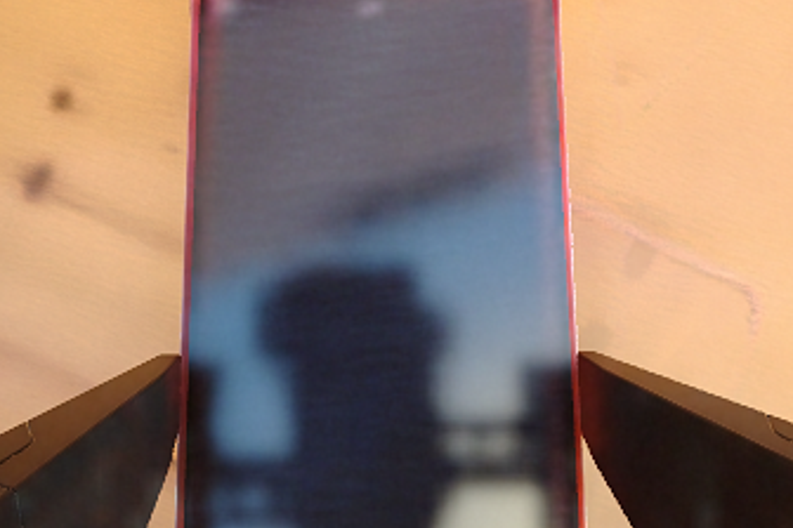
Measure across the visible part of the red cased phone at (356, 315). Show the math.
Real size ~ 7.5 cm
Endpoints: (182, 315), (575, 315)
Apparent size = 575 - 182 = 393 px
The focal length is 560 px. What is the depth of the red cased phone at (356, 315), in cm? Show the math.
Distance = focal length * real size / apparent size = 560 * 7.5 / 393 = 10.7 cm
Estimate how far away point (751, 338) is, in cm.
19.1
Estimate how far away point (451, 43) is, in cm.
11.4
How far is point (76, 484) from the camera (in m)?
0.069
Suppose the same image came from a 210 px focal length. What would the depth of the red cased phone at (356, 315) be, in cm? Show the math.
Distance = focal length * real size / apparent size = 210 * 7.5 / 393 = 4.0 cm
